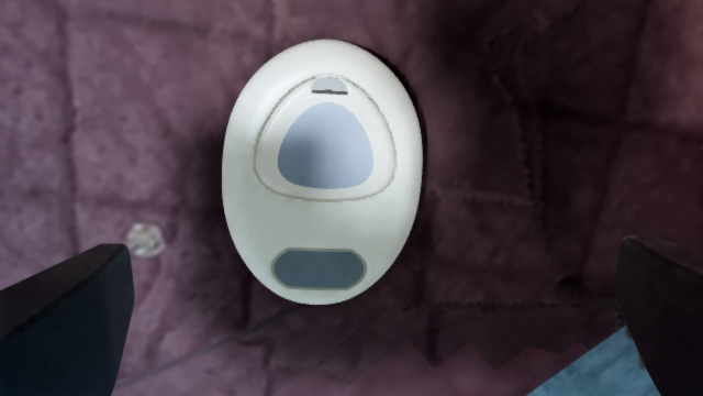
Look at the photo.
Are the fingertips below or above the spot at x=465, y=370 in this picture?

In the picture, the fingertips are above the spot at x=465, y=370.

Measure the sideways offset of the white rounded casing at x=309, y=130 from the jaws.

That's 11 mm left.

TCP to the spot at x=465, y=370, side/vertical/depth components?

37 mm right, 83 mm down and 86 mm forward to reach the spot at x=465, y=370.

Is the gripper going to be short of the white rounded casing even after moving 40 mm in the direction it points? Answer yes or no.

yes

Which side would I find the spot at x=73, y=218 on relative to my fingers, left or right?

left

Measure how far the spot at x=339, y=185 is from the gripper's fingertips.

Roughly 74 mm.

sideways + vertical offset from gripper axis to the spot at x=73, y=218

In the gripper's frame, pointing the fingers straight at the spot at x=73, y=218 calls for a shift of 79 mm left and 28 mm down.

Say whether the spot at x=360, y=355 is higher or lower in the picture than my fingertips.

The spot at x=360, y=355 is lower in the picture.

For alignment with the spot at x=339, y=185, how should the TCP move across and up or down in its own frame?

Aligning the claw with the spot at x=339, y=185 in the gripper frame takes 3 mm left and 13 mm down.

